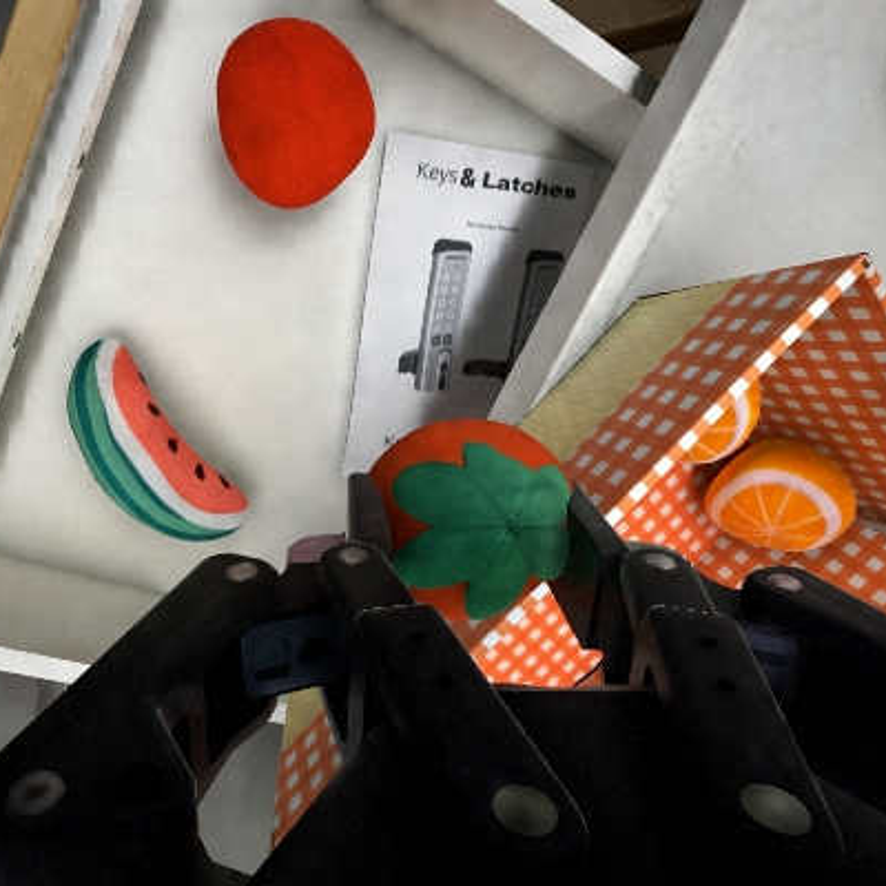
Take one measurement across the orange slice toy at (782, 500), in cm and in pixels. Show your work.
True size: about 4.9 cm
Endpoints: (761, 544), (809, 447)
Apparent size = sqrt((809 - 761)^2 + (544 - 447)^2) = 108 px
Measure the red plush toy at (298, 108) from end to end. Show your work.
True size: about 7.2 cm
Endpoints: (221, 135), (369, 85)
Apparent size = sqrt((369 - 221)^2 + (135 - 85)^2) = 156 px
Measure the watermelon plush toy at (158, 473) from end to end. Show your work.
True size: about 12.0 cm
Endpoints: (74, 367), (211, 540)
Apparent size = sqrt((211 - 74)^2 + (540 - 367)^2) = 221 px
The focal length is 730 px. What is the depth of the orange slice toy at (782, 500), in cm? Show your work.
Distance from the camera = focal length * true size / apparent size = 730 * 4.9 / 108 = 33.1 cm
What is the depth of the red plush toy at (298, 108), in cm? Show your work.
Distance from the camera = focal length * true size / apparent size = 730 * 7.2 / 156 = 33.7 cm
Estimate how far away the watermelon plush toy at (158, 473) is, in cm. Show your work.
Distance from the camera = focal length * true size / apparent size = 730 * 12.0 / 221 = 39.6 cm
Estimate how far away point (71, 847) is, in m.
0.069
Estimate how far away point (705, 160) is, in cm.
29.9
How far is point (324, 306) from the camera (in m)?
0.440
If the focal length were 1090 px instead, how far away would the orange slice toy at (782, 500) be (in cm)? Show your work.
Distance from the camera = focal length * true size / apparent size = 1090 * 4.9 / 108 = 49.5 cm
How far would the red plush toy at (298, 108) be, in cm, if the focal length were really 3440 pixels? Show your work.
Distance from the camera = focal length * true size / apparent size = 3440 * 7.2 / 156 = 158.8 cm
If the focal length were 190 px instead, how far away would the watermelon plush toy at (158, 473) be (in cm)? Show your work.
Distance from the camera = focal length * true size / apparent size = 190 * 12.0 / 221 = 10.3 cm
